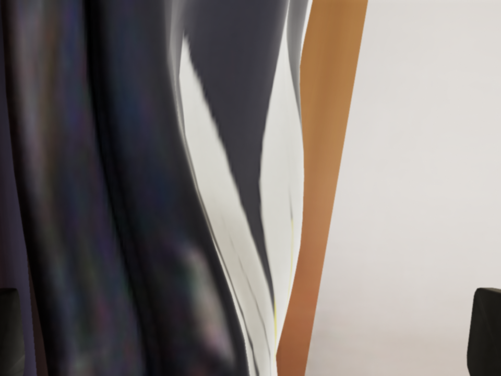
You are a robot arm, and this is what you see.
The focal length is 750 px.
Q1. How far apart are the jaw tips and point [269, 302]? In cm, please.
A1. Approx. 0.8 cm

